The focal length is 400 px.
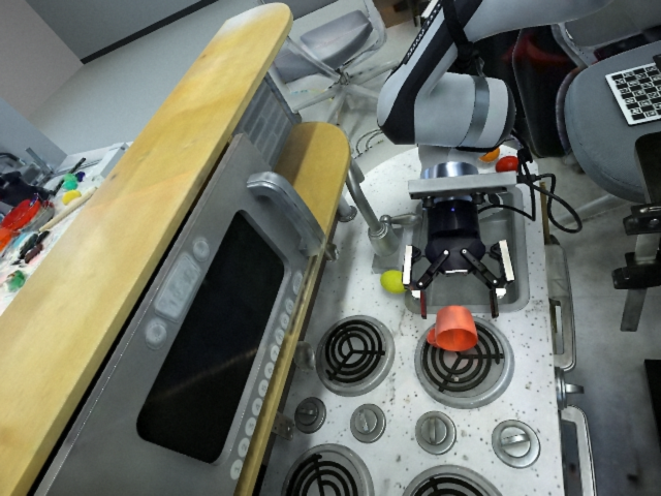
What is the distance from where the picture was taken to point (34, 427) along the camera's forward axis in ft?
0.739

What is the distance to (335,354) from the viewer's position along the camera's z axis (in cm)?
64.4

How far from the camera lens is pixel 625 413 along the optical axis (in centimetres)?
91.1

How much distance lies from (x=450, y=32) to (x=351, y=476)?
1.739ft

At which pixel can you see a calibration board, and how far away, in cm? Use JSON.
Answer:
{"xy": [630, 88], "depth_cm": 86.7}

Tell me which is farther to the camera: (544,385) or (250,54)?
(544,385)

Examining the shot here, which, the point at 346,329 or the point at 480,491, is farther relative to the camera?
the point at 346,329

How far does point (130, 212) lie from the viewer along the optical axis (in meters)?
0.341

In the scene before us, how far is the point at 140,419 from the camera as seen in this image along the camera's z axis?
0.868ft

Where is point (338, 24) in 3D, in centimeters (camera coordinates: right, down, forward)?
(3.4, -97.9, 176.6)

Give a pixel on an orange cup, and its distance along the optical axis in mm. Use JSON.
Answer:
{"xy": [452, 323], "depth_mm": 526}

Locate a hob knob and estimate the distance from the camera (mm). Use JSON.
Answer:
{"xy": [362, 420], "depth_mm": 555}

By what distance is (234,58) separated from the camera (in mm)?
472

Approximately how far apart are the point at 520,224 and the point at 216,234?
1.711ft

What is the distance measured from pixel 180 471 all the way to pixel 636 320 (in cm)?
56.5

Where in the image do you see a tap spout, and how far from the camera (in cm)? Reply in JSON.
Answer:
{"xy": [358, 195], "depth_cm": 63.0}

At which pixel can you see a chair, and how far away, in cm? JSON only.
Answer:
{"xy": [339, 31], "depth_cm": 176.3}

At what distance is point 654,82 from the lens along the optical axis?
2.791 ft

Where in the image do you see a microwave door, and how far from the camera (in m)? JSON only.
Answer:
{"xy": [187, 337], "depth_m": 0.303}

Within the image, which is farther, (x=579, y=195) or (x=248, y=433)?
(x=579, y=195)

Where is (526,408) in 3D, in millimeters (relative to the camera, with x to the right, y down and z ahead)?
(241, 198, 497)

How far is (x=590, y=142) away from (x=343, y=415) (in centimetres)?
73.6

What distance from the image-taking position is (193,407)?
30.3 centimetres
